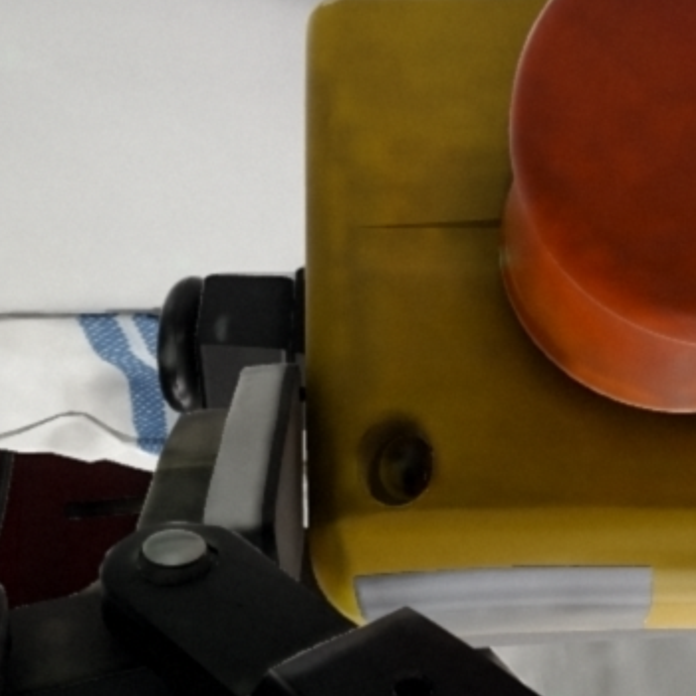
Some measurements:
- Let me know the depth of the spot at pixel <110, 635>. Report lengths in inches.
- 4.4 in
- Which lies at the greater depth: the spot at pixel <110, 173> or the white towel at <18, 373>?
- the white towel at <18, 373>
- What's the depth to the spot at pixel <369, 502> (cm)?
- 14.3 cm
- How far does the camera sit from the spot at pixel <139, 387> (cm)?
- 38.9 cm
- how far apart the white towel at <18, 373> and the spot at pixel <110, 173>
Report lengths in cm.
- 12.4 cm
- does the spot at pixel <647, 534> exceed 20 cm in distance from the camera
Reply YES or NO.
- NO
